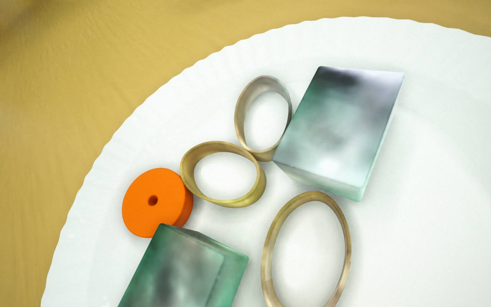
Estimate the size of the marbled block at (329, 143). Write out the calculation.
True size ≈ 4.7 cm
Endpoints: (313, 187), (358, 69)
Size in the image = sqrt((358 - 313)^2 + (187 - 69)^2) = 126 px
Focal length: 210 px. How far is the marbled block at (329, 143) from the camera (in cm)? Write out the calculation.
Distance from the camera = focal length * true size / size in the image = 210 * 4.7 / 126 = 7.8 cm
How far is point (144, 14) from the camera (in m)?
0.222
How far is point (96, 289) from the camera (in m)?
0.098
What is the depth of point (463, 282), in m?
0.068
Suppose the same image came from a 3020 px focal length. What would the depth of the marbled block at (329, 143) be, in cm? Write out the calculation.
Distance from the camera = focal length * true size / size in the image = 3020 * 4.7 / 126 = 112.7 cm
